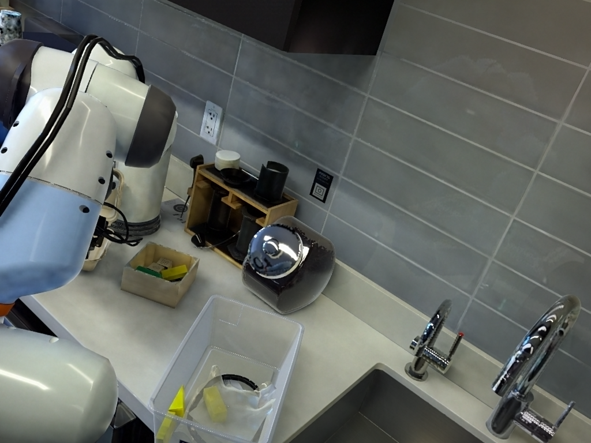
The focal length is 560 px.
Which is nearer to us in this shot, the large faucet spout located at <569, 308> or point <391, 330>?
large faucet spout located at <569, 308>
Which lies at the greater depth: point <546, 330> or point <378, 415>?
point <378, 415>
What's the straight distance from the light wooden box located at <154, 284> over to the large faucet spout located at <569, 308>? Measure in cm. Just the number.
81.5
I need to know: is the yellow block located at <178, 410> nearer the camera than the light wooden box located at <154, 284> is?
Yes.
